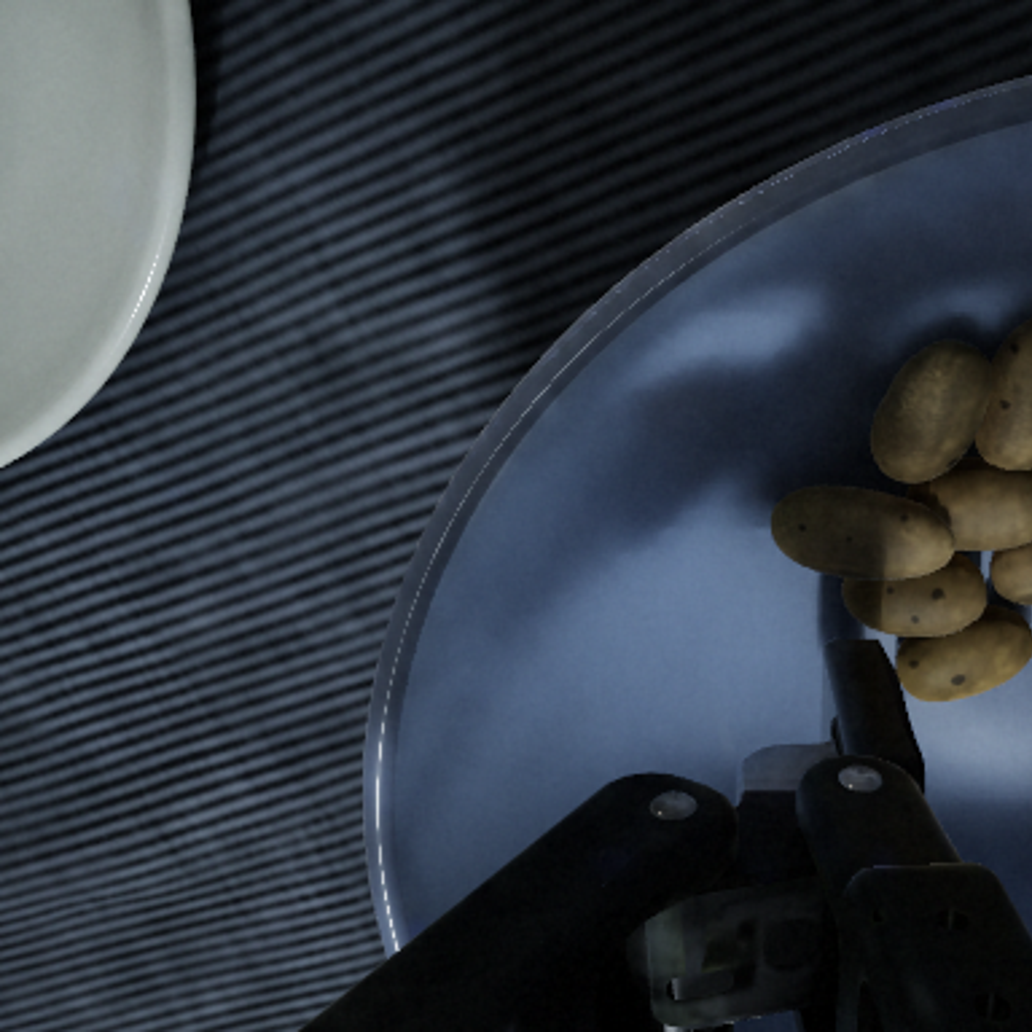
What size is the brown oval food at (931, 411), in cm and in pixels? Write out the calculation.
Actual size ≈ 2.0 cm
Opposite edges: (897, 480), (965, 344)
Size in the image = √((965 - 897)² + (480 - 344)²) = 152 px
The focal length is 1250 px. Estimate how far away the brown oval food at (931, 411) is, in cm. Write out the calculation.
Depth = focal length × actual size / size in the image = 1250 × 2.0 / 152 = 16.4 cm
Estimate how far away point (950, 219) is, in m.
0.137
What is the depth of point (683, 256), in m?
0.096
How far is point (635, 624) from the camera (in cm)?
16.5
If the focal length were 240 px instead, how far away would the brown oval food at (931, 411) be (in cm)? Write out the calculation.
Depth = focal length × actual size / size in the image = 240 × 2.0 / 152 = 3.2 cm
